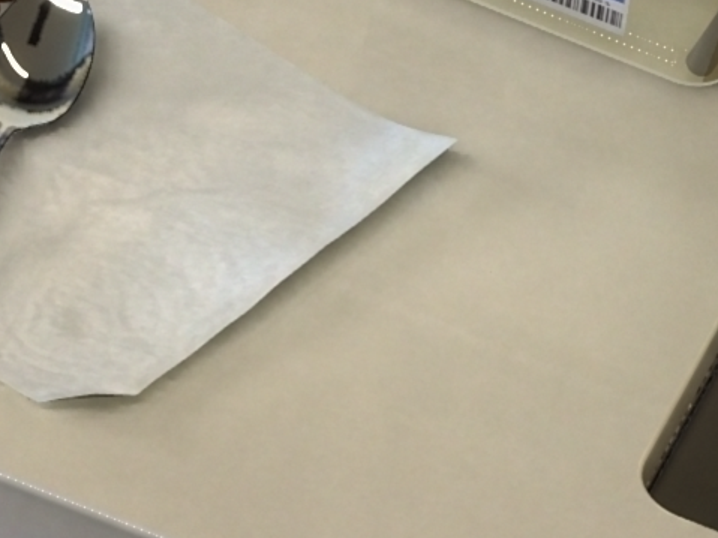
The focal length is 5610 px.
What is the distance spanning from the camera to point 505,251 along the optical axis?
172.5 centimetres

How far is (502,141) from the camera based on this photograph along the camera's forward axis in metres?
1.76

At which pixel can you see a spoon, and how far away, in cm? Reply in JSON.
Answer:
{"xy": [56, 14], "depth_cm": 175.2}

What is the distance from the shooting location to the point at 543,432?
166.8 centimetres

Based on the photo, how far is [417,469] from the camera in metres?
1.65

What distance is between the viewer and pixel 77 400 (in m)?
1.65

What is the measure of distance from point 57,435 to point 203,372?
5.3 cm

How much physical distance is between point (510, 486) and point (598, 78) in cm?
19.1

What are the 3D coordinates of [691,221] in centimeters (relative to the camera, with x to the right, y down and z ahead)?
(10.3, -1.5, 174.7)

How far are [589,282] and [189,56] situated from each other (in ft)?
0.50

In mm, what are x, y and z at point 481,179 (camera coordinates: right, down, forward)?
(38, -28, 1748)

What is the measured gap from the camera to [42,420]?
5.392 ft

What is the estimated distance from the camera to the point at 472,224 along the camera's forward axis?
173.2cm

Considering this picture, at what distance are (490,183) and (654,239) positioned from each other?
5.4 centimetres

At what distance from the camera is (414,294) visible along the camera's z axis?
5.594 feet
